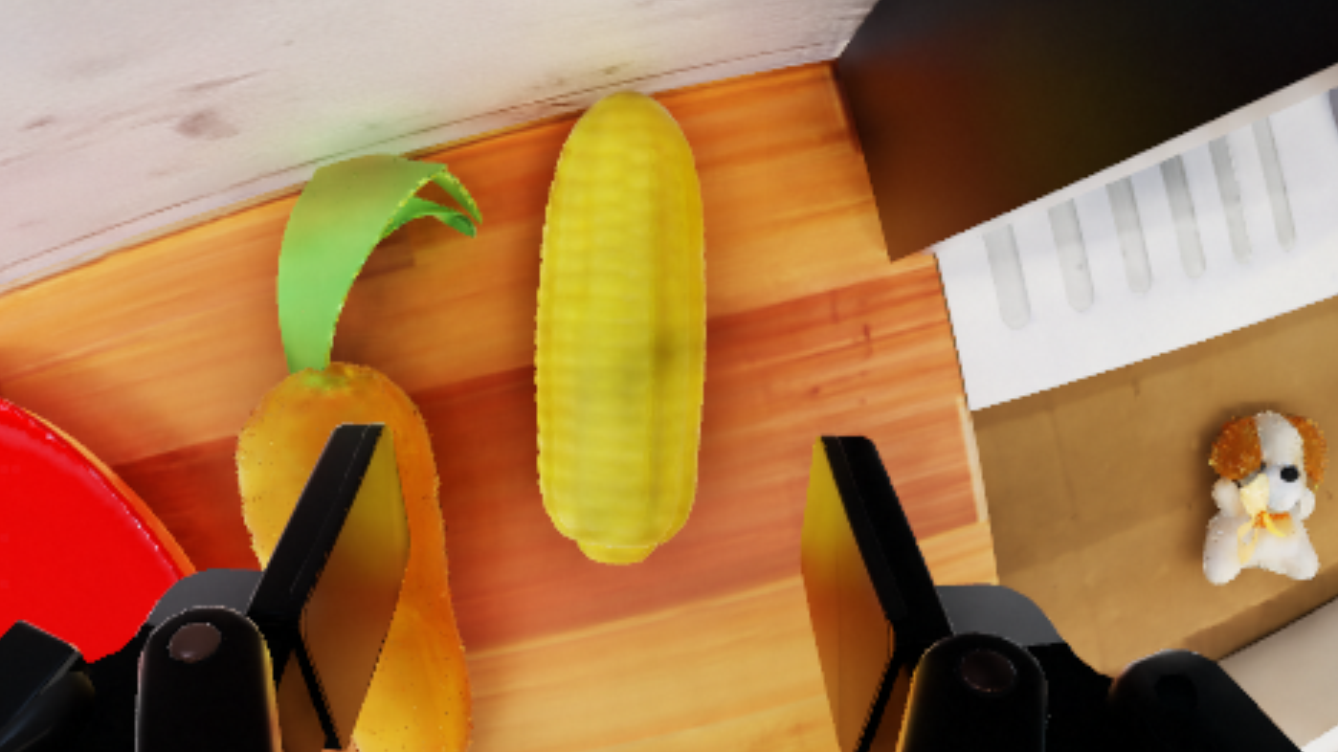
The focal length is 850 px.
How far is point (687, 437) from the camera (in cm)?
15.6
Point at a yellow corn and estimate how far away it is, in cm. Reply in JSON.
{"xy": [635, 414], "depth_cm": 15.0}
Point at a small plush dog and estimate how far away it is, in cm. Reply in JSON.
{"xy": [1267, 469], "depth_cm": 24.7}
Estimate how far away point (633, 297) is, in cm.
14.9
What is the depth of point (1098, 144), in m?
0.09
